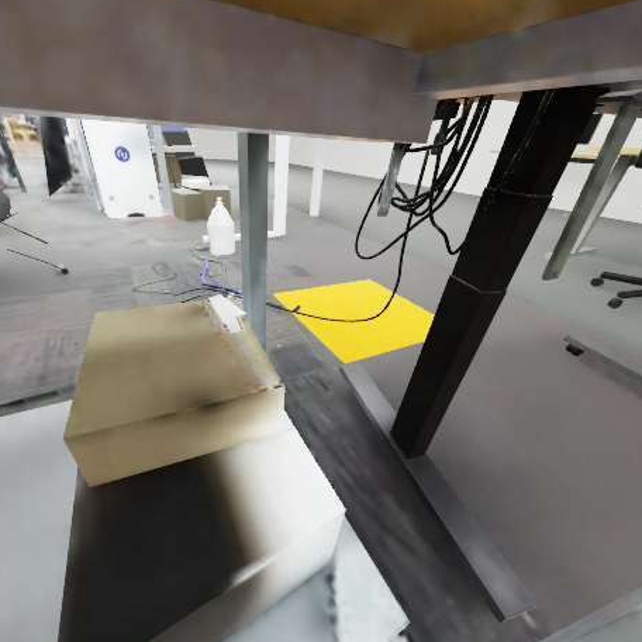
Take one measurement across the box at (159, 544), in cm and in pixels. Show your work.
Real size: about 22.7 cm
Edge pixels: (112, 481), (229, 637)
Size in the image = sqrt((229 - 112)^2 + (637 - 481)^2) = 195 px
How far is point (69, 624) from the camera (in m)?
0.258
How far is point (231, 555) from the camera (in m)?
0.308
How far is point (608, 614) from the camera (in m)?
0.203
